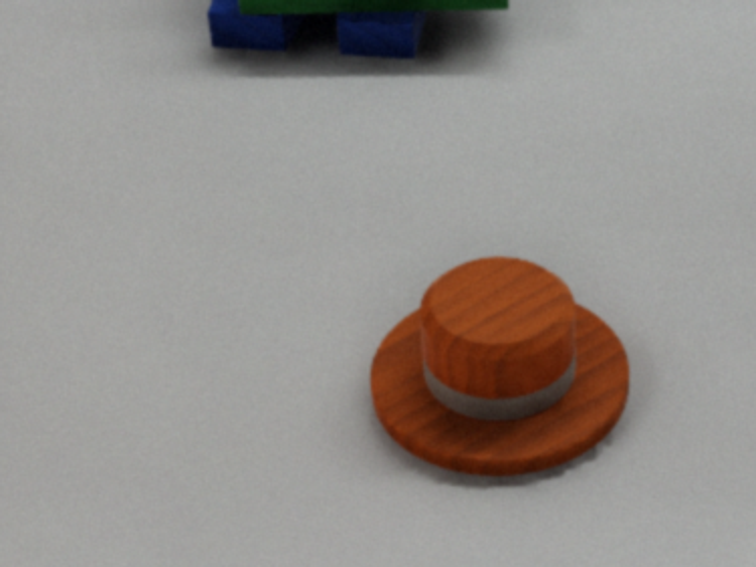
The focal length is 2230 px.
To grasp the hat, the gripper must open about 3.0cm.
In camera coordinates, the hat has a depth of 29.6cm.
